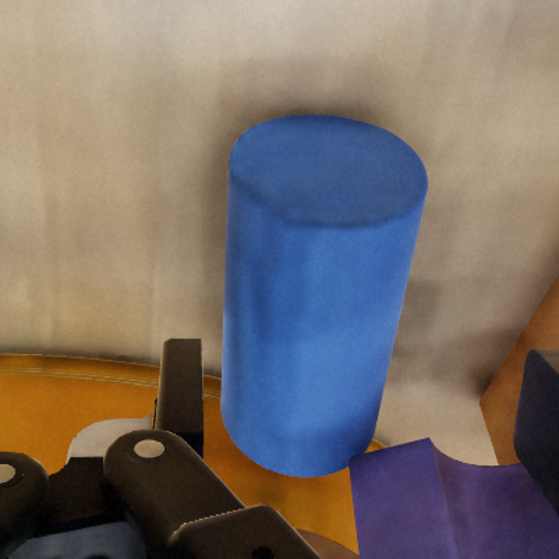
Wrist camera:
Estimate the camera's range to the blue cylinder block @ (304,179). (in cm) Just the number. 16.7
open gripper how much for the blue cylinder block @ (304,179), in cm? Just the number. 3.7
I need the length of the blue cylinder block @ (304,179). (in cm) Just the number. 8.2
